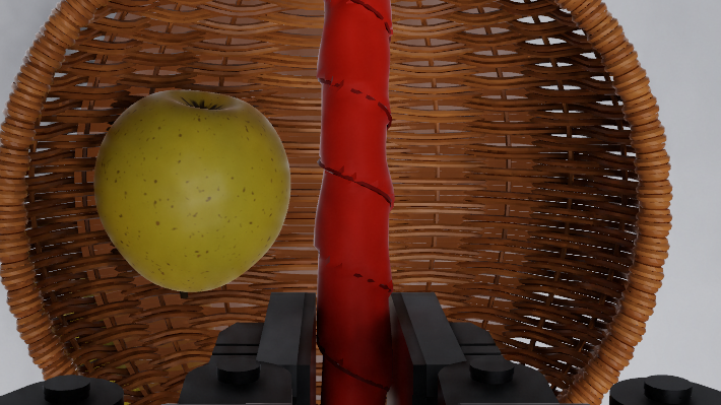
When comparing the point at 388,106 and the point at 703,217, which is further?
the point at 703,217

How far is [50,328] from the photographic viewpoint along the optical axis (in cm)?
28.4

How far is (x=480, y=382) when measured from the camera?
124 millimetres

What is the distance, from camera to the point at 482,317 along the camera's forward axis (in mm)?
358

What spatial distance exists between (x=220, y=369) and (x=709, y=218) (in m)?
0.425

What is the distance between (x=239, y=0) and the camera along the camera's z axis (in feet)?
1.113

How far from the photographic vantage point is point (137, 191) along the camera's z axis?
30.7cm

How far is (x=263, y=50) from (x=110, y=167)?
6.8 centimetres

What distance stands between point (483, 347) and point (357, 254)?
0.070 feet

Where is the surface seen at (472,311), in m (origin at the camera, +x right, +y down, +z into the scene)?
(0.036, 0.035, 0.361)

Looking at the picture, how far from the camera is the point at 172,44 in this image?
0.342 m

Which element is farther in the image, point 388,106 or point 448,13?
point 448,13

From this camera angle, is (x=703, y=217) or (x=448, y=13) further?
(x=703, y=217)

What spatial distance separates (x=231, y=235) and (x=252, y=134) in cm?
3.0

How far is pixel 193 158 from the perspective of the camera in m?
0.305

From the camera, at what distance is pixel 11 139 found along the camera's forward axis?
0.896ft

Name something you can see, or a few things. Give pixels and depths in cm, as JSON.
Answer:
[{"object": "yellow green fruit", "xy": [207, 191], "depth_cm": 30.5}]

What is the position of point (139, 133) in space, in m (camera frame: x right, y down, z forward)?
(-0.062, -0.019, 0.310)
